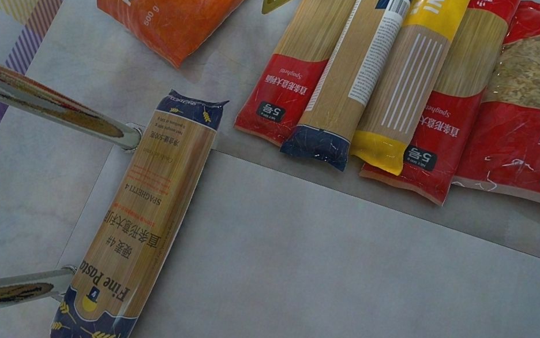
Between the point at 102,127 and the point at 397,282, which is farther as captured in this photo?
the point at 102,127

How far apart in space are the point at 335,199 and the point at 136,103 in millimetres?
320

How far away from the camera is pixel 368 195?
31.4 cm

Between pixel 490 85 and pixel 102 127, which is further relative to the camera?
pixel 490 85

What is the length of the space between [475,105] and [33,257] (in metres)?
0.577

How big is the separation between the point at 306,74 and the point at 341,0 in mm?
107

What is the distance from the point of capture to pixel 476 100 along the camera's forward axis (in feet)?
0.936

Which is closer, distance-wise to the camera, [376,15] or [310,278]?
[310,278]

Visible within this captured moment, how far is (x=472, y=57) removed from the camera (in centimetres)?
29.4

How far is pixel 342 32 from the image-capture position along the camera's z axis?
1.075 ft

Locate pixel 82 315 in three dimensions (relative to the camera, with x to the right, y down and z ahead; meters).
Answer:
(-0.165, 0.128, 0.255)

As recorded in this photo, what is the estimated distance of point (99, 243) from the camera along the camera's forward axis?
0.890 feet

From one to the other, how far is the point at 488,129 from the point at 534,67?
0.078 m

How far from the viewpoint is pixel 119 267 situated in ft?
0.844

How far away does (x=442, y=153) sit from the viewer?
0.914 feet

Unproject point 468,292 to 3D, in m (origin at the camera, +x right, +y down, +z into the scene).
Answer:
(0.158, 0.097, 0.220)

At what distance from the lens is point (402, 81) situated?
0.281 metres
